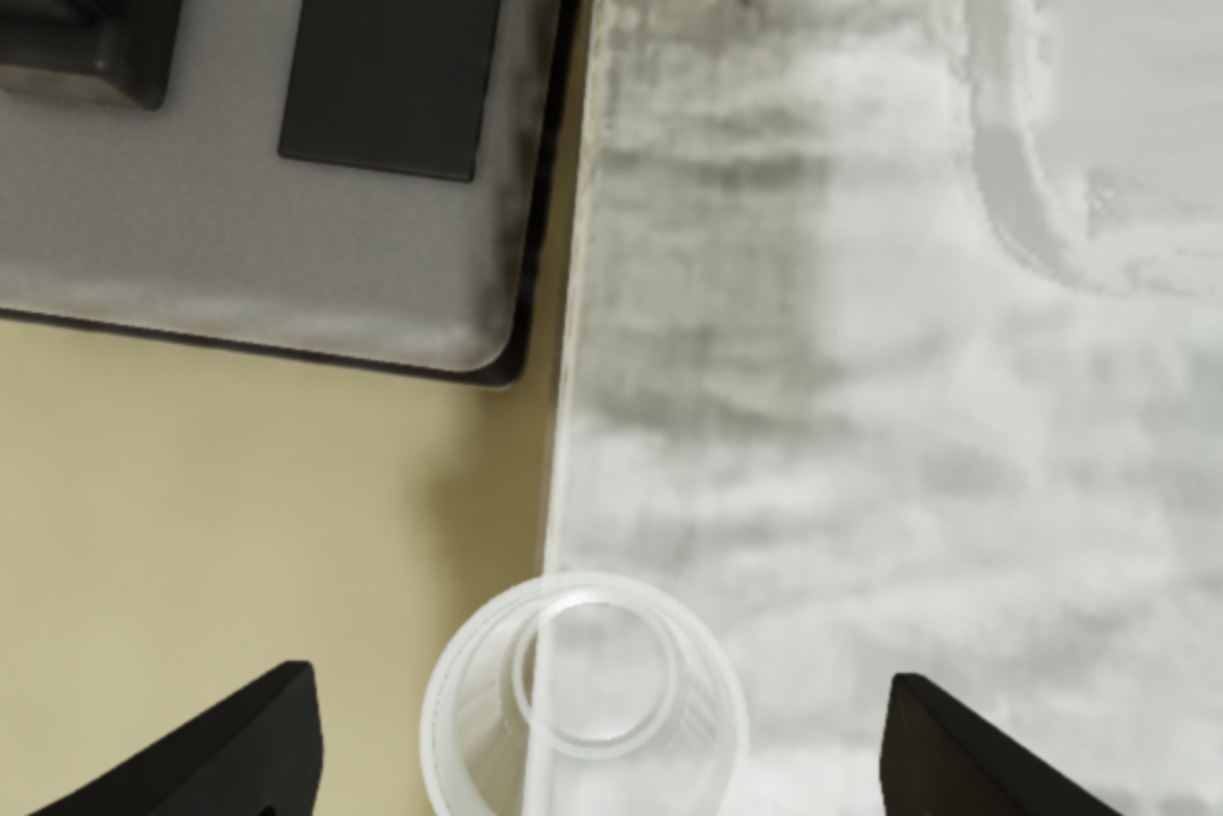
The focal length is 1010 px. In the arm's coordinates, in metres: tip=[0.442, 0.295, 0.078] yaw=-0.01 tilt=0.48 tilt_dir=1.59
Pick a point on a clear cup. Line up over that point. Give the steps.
Clear cup: at (615, 796)
Spot straight below the gripper: (614, 604)
Offset right in the picture ≈ 0.000 m
Offset up in the picture ≈ -0.029 m
Picture right, in the arm's axes = (cos(yaw), sin(yaw)) = (cos(-0.01), sin(-0.01)) = (1.000, -0.010)
Picture up, in the arm's axes = (-sin(yaw), cos(yaw)) = (0.010, 1.000)
Move = offset right × picture right + offset up × picture up = 0.000 × (1.000, -0.010) + (-0.029) × (0.010, 1.000) = (0.000, -0.029) m
Goal = tip + move = (0.442, 0.295) + (0.000, -0.029) = (0.442, 0.266) m
Distance to move = √(0.000² + (-0.029)²) = 0.029 m
Lined up already (within 0.02 m)? 0.029 ≥ 0.02, so no
